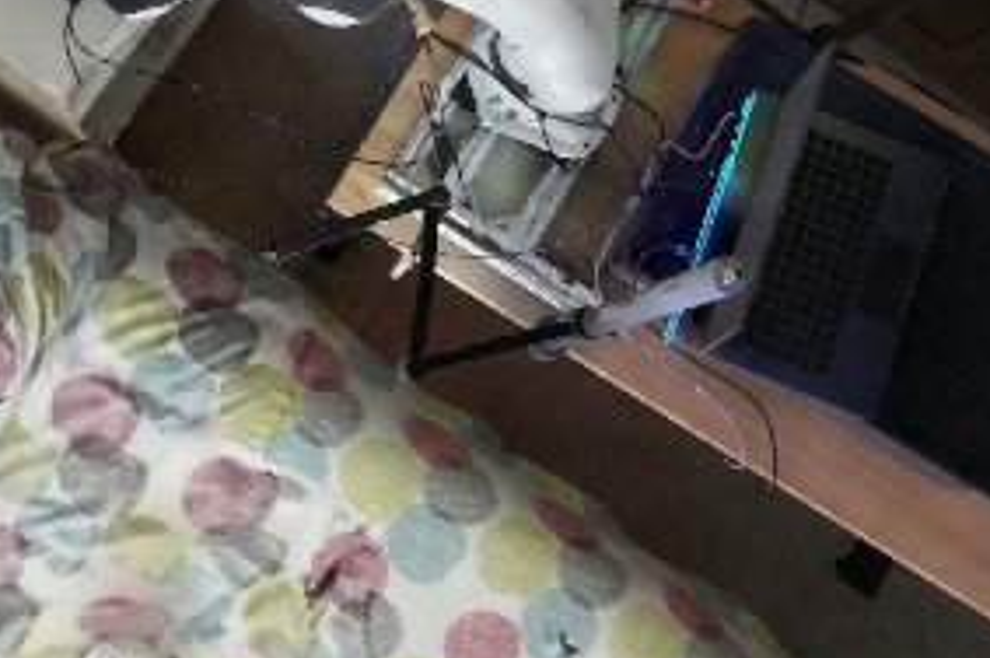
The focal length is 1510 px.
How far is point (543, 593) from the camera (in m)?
2.310
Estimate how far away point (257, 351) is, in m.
2.399
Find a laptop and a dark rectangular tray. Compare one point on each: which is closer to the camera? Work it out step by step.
Laptop: pixel (788, 173), depth ≈ 169.8 cm
Dark rectangular tray: pixel (981, 330), depth ≈ 195.0 cm
Compare the depths: 169.8 < 195.0
Closer to the camera: laptop
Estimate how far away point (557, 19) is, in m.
1.715
